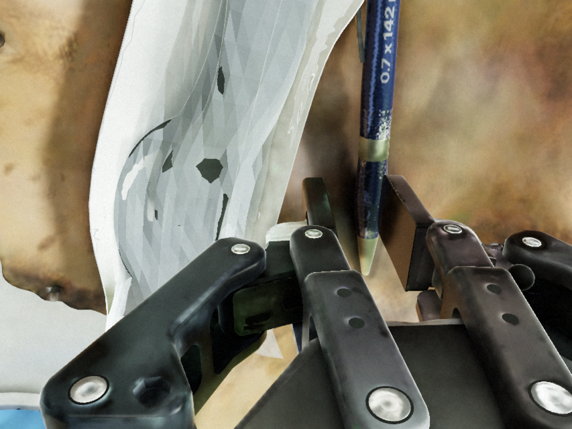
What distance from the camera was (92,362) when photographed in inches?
3.39

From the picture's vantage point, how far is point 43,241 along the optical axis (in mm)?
136

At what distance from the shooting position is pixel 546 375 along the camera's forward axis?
7.8 cm

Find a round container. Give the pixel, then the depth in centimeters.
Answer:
(24,399), 20.8 centimeters

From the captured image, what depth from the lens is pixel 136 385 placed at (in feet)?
0.27

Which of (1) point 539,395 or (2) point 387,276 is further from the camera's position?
(2) point 387,276

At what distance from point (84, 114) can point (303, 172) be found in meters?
0.08

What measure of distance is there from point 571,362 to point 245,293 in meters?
0.07

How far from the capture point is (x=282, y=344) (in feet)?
0.64

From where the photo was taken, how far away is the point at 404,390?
7.5 centimetres

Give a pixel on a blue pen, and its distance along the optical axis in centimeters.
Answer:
[375, 155], 17.2 centimeters

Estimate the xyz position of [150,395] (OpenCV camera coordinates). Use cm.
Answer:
(-2.2, 3.0, 8.4)

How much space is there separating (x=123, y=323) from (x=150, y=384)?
1.6cm

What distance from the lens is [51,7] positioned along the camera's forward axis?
0.372 ft

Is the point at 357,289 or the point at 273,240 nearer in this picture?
the point at 357,289

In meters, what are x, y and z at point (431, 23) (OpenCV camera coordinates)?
(0.049, -0.064, 0.168)

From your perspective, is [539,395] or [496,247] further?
[496,247]

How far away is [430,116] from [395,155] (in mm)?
19

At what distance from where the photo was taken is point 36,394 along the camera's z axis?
0.698ft
